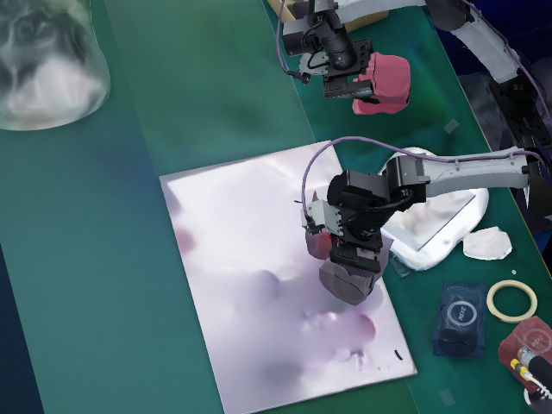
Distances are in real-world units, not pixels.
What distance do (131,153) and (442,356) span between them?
0.804 m

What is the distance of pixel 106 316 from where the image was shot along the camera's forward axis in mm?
2894

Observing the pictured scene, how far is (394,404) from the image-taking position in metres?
2.773

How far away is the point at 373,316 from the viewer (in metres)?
2.883

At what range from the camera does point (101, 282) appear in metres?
2.942

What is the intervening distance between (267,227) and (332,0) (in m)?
0.476

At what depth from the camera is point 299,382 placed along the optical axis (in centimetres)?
279.4

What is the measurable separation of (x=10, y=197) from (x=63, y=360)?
0.416 m

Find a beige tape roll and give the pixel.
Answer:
(531,312)

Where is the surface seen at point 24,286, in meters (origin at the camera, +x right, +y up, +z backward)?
(-0.499, -0.158, -2.937)

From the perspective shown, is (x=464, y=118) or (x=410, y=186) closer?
(x=410, y=186)

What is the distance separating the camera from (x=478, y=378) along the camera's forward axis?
280.6 centimetres

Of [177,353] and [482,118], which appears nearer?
[177,353]

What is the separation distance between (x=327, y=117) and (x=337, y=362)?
0.618 m

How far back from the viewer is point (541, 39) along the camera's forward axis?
158.51 inches

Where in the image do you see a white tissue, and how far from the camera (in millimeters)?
(492, 244), 2978 millimeters

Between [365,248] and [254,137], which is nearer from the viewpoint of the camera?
[365,248]

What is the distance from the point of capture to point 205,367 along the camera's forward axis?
2823mm

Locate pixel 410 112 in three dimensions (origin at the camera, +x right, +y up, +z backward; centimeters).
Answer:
(29.0, 20.5, -320.4)
